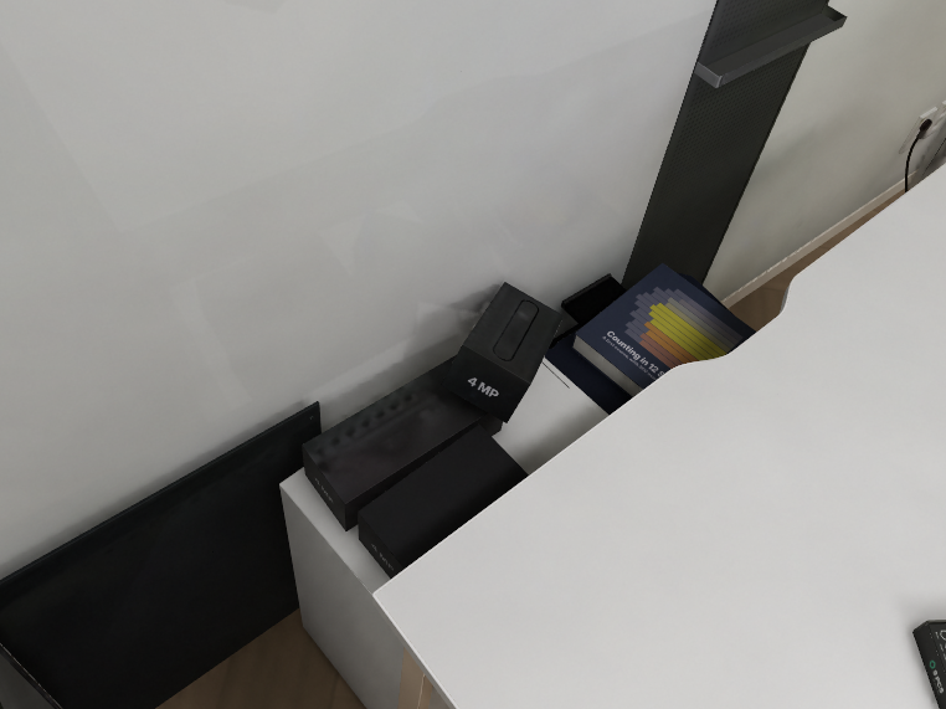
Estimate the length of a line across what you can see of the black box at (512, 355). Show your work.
Physical size ≈ 10.1 cm
Endpoints: (470, 331), (537, 370)
Apparent size = √((537 − 470)² + (370 − 331)²) = 78 px
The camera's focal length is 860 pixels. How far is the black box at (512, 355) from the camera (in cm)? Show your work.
Distance from the camera = focal length × physical size ÷ apparent size = 860 × 10.1 ÷ 78 = 111.4 cm
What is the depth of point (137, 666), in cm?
127.4
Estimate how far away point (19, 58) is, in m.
0.597
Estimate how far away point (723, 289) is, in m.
2.048
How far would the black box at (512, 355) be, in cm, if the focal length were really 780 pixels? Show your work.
Distance from the camera = focal length × physical size ÷ apparent size = 780 × 10.1 ÷ 78 = 101.0 cm
